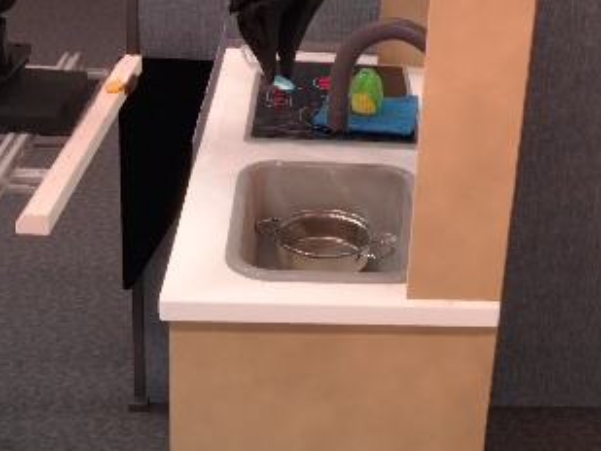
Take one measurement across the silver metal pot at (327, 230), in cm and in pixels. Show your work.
Actual size: about 11.1 cm
Edge pixels: (274, 241), (386, 241)
Apparent size = 386 - 274 = 112 px
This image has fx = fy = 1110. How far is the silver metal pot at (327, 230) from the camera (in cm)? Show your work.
Distance = focal length * actual size / apparent size = 1110 * 11.1 / 112 = 110.0 cm
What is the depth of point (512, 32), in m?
0.852
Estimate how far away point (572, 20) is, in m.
1.625
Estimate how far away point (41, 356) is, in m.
1.892
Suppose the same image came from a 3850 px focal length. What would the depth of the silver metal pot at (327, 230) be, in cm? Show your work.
Distance = focal length * actual size / apparent size = 3850 * 11.1 / 112 = 381.6 cm
